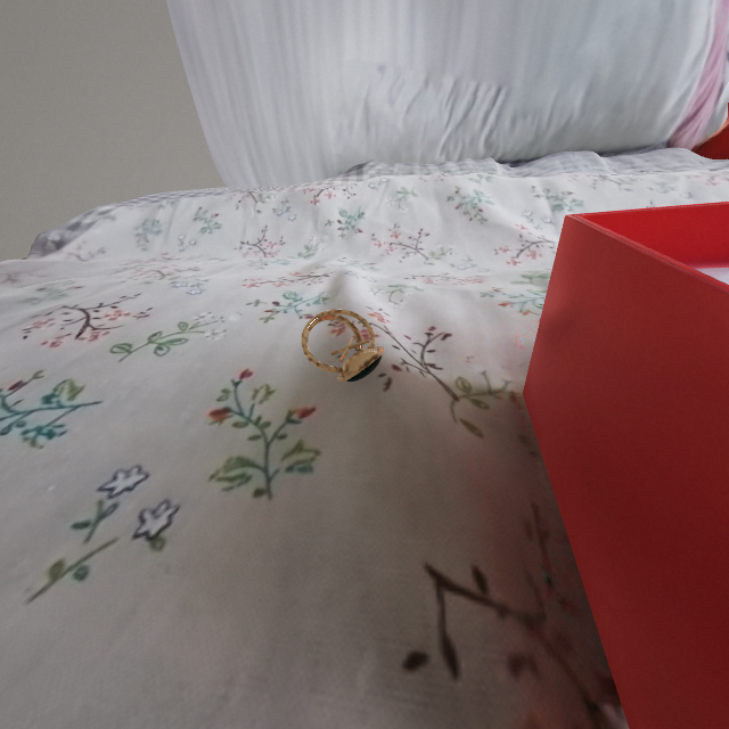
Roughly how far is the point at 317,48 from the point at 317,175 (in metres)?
0.19

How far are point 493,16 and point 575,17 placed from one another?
10.5 centimetres

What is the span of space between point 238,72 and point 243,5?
0.09m

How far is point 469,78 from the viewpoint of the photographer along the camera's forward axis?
42.9 cm

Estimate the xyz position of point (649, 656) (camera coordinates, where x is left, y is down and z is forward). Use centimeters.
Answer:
(-4.0, 4.1, 3.9)

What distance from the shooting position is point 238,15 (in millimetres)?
491

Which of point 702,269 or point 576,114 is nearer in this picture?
point 702,269

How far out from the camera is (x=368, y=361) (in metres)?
0.08

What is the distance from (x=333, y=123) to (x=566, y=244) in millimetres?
644

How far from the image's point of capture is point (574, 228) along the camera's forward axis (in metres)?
0.06

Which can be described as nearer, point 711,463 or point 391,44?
point 711,463

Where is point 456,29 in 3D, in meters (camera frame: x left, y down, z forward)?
(-0.135, -0.495, 0.407)

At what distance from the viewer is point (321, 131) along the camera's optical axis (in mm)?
545

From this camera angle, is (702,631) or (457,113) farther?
(457,113)

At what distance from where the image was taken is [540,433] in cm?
8.2

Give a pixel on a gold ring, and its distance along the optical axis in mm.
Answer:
(357,363), 85 mm

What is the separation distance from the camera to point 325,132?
54.4 centimetres

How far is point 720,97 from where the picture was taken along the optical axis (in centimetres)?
44.4
